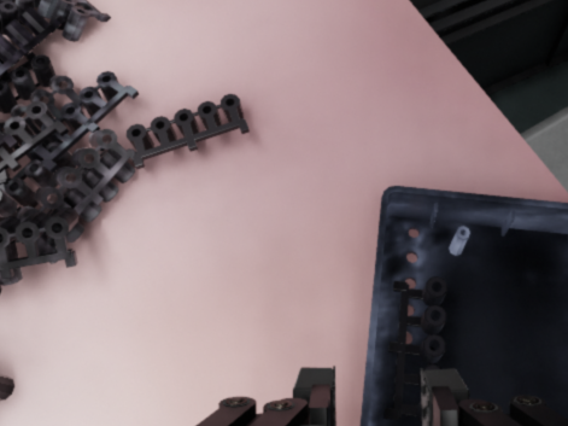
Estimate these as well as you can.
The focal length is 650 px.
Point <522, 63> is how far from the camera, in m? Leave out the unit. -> 1.050
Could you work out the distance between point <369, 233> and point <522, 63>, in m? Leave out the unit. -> 0.910
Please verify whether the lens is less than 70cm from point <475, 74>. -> no
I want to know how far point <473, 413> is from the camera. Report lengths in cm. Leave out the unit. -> 13.4
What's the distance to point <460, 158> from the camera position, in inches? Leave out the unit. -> 10.6
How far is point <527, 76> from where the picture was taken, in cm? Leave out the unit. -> 107.7
